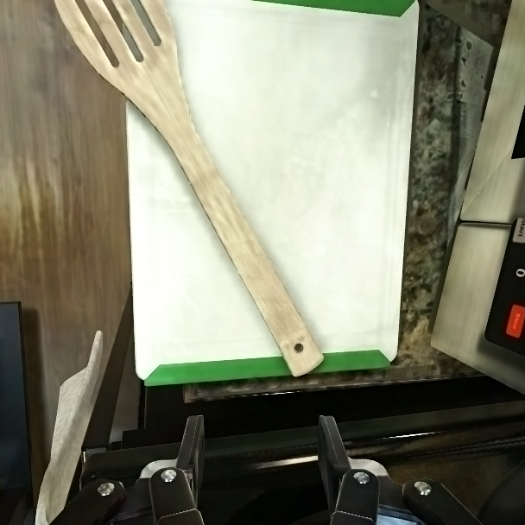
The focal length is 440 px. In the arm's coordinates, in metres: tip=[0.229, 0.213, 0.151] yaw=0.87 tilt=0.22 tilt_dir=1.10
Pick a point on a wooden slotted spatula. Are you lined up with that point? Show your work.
Wooden slotted spatula: pixel (159, 68)
Where the gripper would land: (218, 339)
Offset right in the picture ≈ -0.037 m
Offset up in the picture ≈ 0.181 m
Picture right, in the arm's axes = (cos(yaw), sin(yaw)) = (cos(0.87), sin(0.87)) = (0.645, 0.764)
Picture up, in the arm's axes = (-sin(yaw), cos(yaw)) = (-0.764, 0.645)
Move = offset right · picture right + offset up · picture up = -0.037 · (0.645, 0.764) + 0.181 · (-0.764, 0.645) = (-0.162, 0.088) m
Goal = tip + move = (0.229, 0.213) + (-0.162, 0.088) = (0.067, 0.301) m
Length of the move = √((-0.162)² + 0.088²) = 0.184 m
Lined up (within 0.02 m)? 0.184 ≥ 0.02, so no
